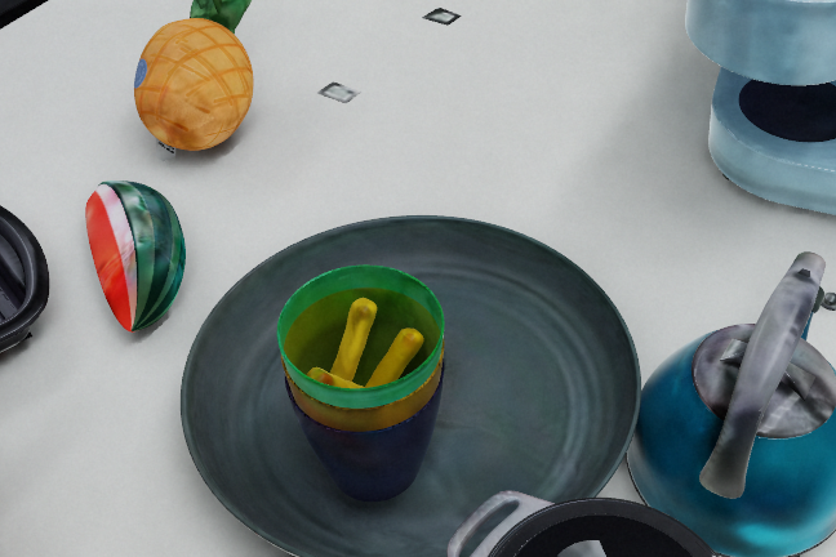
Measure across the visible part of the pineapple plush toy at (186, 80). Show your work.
Actual span ≈ 8.1 cm
Edge pixels: (134, 82), (252, 78)
Span in the image = √((252 − 134)² + (82 − 78)²) = 118 px
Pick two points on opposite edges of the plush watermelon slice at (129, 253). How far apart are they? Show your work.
Actual span ≈ 5.8 cm
Edge pixels: (94, 262), (184, 240)
Span in the image = √((184 − 94)² + (262 − 240)²) = 93 px
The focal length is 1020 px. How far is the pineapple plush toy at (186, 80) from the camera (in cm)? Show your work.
Distance from the camera = focal length × actual span ÷ span in the image = 1020 × 8.1 ÷ 118 = 70.0 cm
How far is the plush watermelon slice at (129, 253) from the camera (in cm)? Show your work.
Distance from the camera = focal length × actual span ÷ span in the image = 1020 × 5.8 ÷ 93 = 63.6 cm
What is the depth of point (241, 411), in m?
0.576
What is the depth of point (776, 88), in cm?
73.6
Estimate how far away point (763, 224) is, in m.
0.701
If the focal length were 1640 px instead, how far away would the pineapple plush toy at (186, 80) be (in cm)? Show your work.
Distance from the camera = focal length × actual span ÷ span in the image = 1640 × 8.1 ÷ 118 = 112.6 cm
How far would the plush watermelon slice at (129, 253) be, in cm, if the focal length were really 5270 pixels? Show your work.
Distance from the camera = focal length × actual span ÷ span in the image = 5270 × 5.8 ÷ 93 = 328.7 cm
